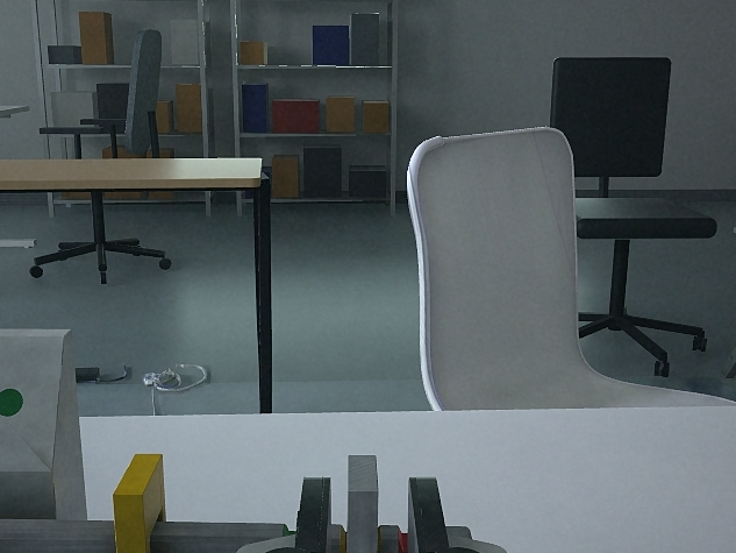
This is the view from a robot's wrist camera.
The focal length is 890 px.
Who's farther from the camera here, the point at (619,489) or the point at (227,424)? Reply in plain English. Answer: The point at (227,424) sits farther back.
depth from camera for the point at (426,317)
Reply in plain English. Answer: The depth is 127.5 cm.
How far is the point at (74,459) from me, looking through this camera? Reply in plain English. Answer: About 30.0 cm from the camera.
